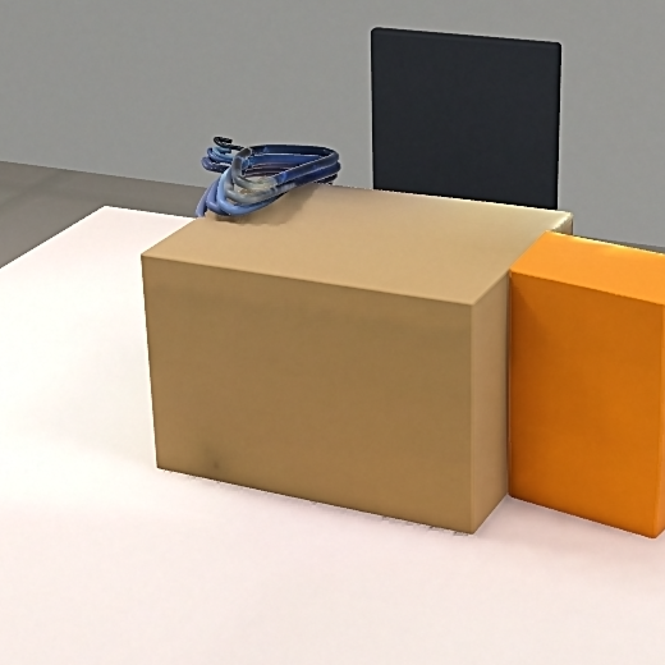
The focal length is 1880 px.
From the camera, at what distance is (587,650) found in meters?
1.846

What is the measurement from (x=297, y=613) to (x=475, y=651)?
191 mm

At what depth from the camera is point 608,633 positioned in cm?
187.3

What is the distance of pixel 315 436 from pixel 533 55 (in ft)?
5.804

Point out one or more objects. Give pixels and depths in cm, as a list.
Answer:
- brown cardboard box [266, 335]: 207.6 cm

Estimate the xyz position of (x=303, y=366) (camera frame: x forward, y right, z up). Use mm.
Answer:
(2069, -32, -37)

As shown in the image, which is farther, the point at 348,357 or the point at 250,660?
the point at 348,357

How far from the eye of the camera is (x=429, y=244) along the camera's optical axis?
2105 millimetres

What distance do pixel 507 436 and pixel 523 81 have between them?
1.732m

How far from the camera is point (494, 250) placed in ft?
6.830

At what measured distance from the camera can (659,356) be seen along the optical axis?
195.0 centimetres

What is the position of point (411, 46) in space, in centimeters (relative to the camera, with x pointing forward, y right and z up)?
(379.5, 15.7, 57.2)

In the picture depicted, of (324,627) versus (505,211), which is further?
(505,211)

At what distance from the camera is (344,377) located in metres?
2.051

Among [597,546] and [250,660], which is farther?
[597,546]

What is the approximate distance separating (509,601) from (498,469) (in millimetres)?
205

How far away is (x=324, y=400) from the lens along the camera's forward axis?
6.806 ft

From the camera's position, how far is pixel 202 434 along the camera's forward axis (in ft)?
7.113
